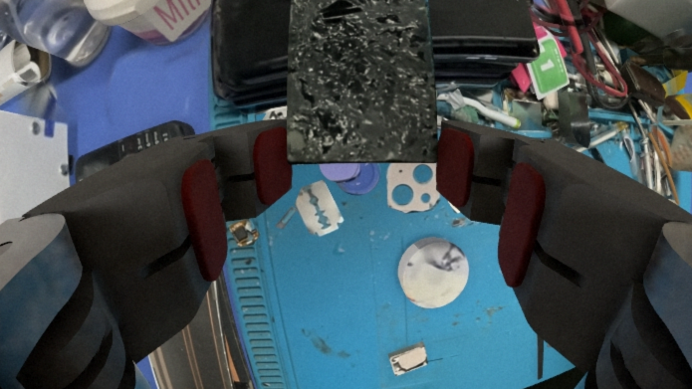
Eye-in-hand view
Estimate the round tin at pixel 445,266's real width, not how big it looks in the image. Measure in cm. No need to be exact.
5

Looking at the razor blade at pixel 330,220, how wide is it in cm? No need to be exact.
2

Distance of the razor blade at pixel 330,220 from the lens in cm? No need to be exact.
19

